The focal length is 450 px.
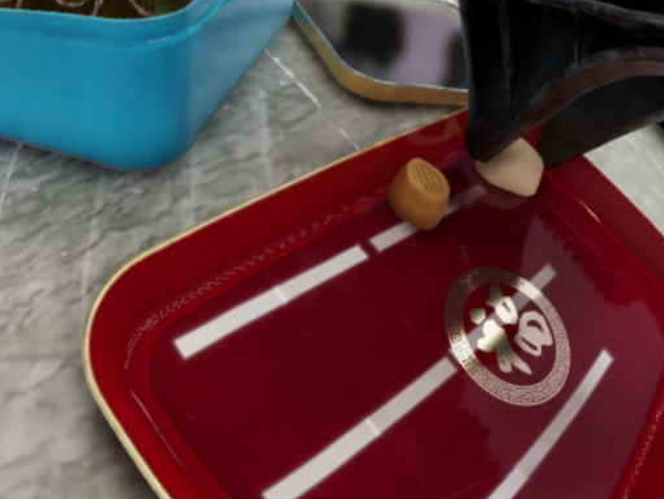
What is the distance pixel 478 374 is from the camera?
13.6 centimetres

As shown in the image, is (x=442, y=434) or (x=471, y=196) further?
(x=471, y=196)

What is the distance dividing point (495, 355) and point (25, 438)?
0.15m

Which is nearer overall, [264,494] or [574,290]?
[264,494]

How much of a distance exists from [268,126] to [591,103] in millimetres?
151

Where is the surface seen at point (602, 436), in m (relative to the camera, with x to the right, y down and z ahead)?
(0.099, 0.065, 0.132)

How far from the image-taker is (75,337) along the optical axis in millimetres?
113

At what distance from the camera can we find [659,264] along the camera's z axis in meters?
0.20

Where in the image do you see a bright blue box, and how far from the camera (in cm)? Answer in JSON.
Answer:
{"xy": [9, 59], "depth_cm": 12.1}

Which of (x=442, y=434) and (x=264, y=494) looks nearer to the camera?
(x=264, y=494)

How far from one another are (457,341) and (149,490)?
10.3 centimetres

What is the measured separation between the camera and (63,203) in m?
0.14

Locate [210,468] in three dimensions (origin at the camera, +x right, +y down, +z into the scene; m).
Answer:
(-0.030, 0.054, 0.099)

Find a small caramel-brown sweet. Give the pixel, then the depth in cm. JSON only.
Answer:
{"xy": [418, 190], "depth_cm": 16.0}

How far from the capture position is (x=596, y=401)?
0.463 ft

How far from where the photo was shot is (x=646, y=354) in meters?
0.16

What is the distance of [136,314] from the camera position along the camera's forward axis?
11.5 centimetres

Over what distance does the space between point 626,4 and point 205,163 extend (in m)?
0.17

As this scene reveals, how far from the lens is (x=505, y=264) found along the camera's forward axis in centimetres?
17.0
